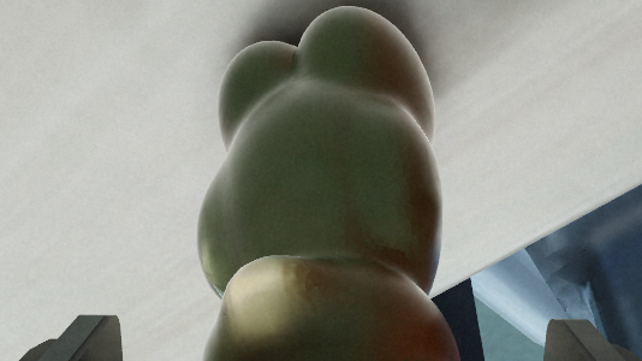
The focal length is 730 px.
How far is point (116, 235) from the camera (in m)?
0.261
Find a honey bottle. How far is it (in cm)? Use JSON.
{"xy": [326, 262], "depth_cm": 13.4}
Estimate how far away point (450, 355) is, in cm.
13.3
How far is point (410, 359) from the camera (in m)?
0.125
